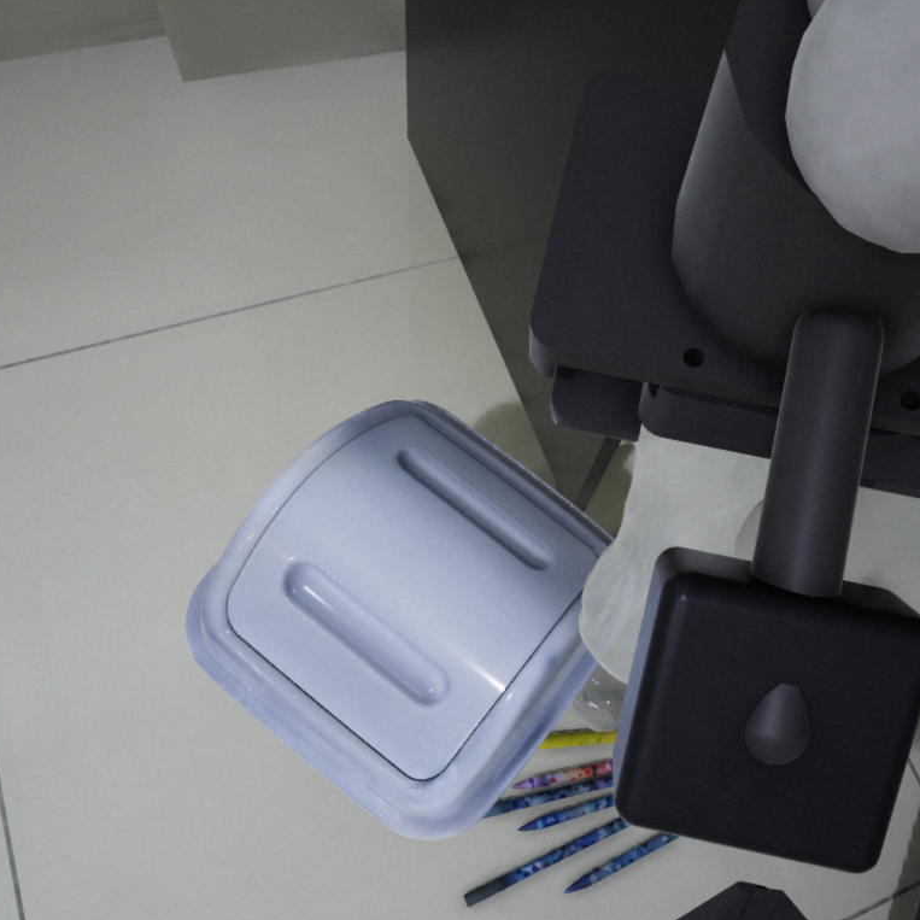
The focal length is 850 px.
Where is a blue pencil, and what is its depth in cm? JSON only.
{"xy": [485, 889], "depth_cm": 56.6}
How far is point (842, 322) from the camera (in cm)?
13.1
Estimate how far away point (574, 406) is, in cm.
18.4
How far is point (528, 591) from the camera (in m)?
0.364
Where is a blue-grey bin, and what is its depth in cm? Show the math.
Position in the image: (449, 557)
Endpoints: (261, 495), (555, 724)
Apparent size = √((555 - 261)² + (724 - 495)²) = 373 px
Physical size ≈ 17.1 cm
Depth = focal length × physical size / apparent size = 850 × 17.1 / 373 = 39.0 cm
